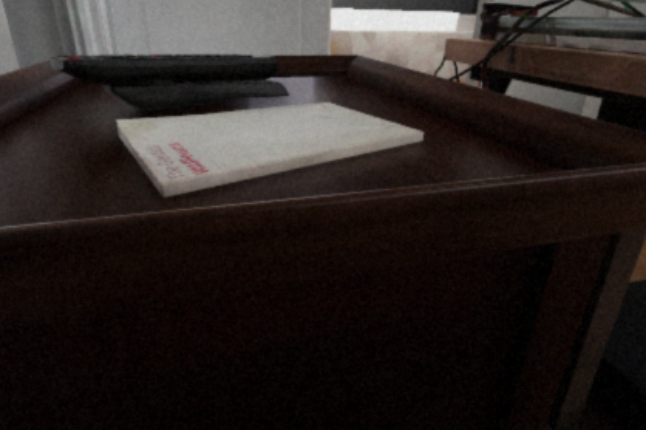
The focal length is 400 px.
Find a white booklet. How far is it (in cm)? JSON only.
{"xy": [237, 155], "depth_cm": 23.4}
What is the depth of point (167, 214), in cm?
12.1
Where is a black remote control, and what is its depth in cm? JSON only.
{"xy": [161, 68], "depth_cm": 34.8}
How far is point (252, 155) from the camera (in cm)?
23.5
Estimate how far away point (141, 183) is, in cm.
21.3
